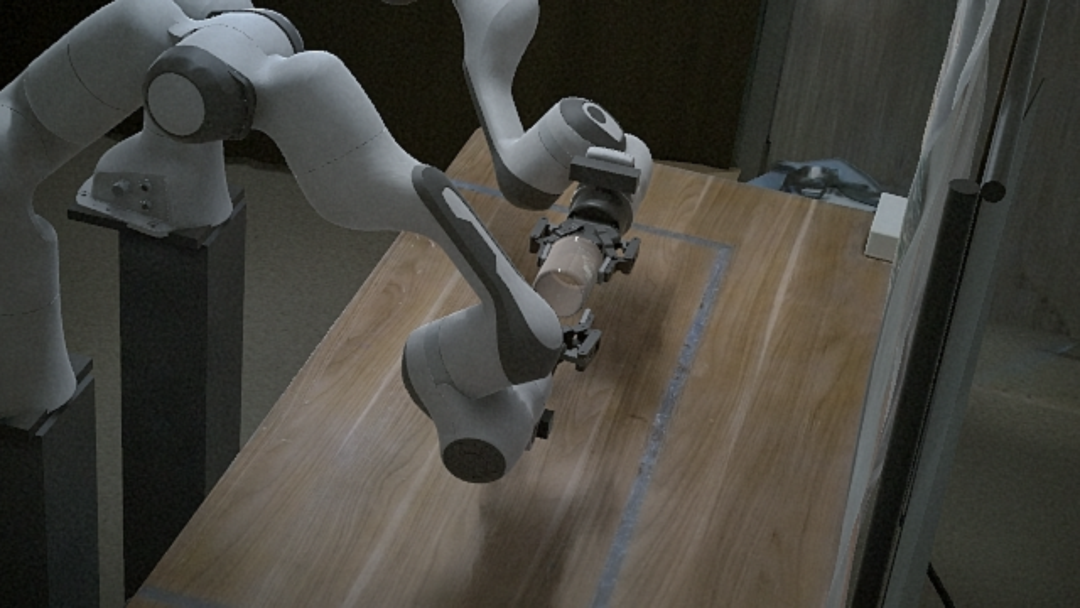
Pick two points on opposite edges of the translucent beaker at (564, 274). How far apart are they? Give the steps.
Real span: about 7.0 cm
Edges: (543, 264), (593, 288)
Apparent span = sqrt((593 - 543)^2 + (288 - 264)^2) = 55 px
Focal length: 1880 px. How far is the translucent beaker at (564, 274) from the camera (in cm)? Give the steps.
Depth = focal length * real span / apparent span = 1880 * 7.0 / 55 = 239.3 cm
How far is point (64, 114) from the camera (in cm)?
204.9
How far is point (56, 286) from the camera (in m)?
2.259
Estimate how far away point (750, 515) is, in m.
2.289
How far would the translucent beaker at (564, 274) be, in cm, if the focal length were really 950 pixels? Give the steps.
Depth = focal length * real span / apparent span = 950 * 7.0 / 55 = 120.9 cm
